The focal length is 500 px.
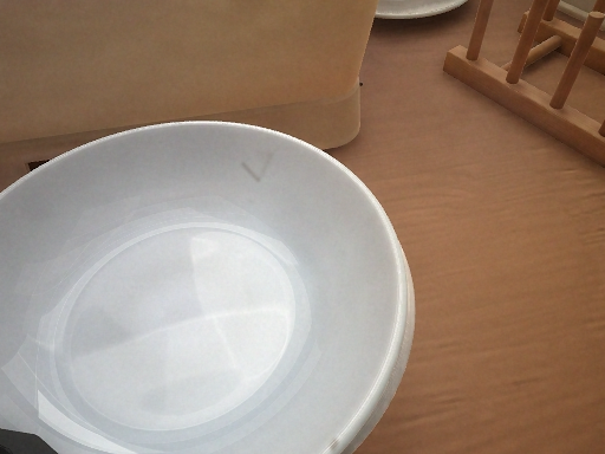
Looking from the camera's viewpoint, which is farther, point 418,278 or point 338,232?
point 418,278

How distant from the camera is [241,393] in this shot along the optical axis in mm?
156

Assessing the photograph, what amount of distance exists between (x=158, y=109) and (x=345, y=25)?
4.75 inches

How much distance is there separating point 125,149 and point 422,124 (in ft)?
0.797

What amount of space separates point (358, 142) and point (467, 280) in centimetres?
13.0

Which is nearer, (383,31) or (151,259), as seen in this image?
(151,259)

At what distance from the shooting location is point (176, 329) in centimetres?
17.1

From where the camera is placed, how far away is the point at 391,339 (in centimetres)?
13.7

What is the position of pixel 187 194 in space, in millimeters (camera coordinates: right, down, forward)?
(-47, -13, 205)

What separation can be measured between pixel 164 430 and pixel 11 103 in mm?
215

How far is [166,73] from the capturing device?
0.923 ft

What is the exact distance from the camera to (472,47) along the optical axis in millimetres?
391

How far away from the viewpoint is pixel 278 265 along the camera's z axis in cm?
18.7

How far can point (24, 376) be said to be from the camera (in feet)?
0.516

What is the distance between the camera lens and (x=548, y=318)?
27.2cm

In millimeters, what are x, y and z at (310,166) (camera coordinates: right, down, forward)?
(3, -23, 189)

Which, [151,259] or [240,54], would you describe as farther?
[240,54]

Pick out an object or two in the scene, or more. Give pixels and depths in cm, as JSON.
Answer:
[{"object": "wooden plate rack", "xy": [461, 69], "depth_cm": 40.4}]
